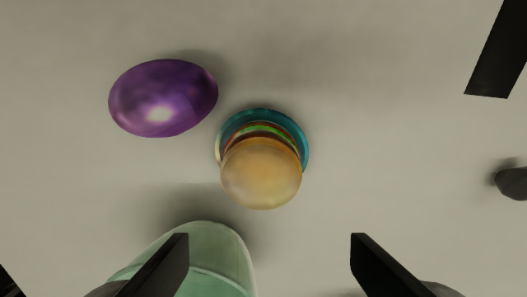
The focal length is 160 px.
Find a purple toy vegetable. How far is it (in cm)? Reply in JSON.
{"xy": [180, 83], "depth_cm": 11.0}
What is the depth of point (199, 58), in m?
0.152
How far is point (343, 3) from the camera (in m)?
0.137
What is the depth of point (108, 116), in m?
0.171
